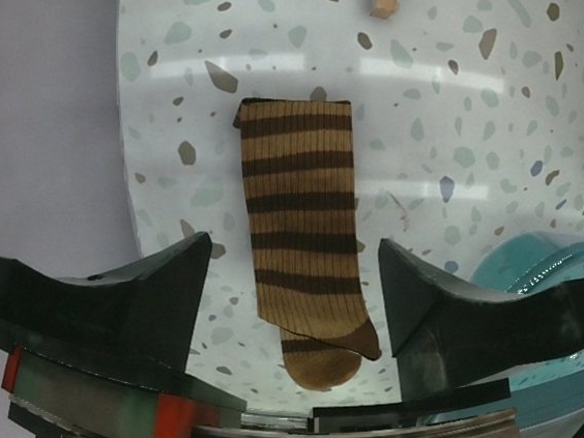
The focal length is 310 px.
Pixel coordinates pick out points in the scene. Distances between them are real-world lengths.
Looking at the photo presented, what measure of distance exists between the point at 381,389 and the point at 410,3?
0.383 meters

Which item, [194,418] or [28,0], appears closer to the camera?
[194,418]

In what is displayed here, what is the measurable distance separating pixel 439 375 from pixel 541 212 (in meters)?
0.230

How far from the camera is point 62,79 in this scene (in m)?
0.168

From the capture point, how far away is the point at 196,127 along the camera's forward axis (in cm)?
21.0

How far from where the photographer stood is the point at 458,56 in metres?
0.173

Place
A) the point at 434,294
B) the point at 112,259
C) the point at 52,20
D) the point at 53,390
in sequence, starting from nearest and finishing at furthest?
the point at 53,390, the point at 434,294, the point at 52,20, the point at 112,259

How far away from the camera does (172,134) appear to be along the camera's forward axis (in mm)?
213

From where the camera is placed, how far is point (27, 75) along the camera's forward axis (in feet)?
0.438

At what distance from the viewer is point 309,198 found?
18.2 cm

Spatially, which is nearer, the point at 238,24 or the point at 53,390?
the point at 53,390

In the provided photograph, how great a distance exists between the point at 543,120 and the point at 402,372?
0.222 metres

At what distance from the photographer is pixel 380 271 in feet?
0.482

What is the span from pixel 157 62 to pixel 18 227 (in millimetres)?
150

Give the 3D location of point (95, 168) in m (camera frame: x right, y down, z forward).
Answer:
(-0.170, -0.042, 0.229)

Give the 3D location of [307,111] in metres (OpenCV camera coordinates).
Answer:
(0.008, -0.061, 0.169)

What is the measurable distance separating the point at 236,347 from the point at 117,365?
29.5 cm

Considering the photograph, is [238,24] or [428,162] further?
[428,162]

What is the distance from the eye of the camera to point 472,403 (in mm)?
66

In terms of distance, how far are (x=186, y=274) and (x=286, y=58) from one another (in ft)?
0.488

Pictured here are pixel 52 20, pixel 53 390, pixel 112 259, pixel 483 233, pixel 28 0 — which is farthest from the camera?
pixel 112 259

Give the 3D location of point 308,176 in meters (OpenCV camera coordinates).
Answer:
(0.009, -0.025, 0.180)

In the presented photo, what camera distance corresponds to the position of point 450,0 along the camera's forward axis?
15.6cm
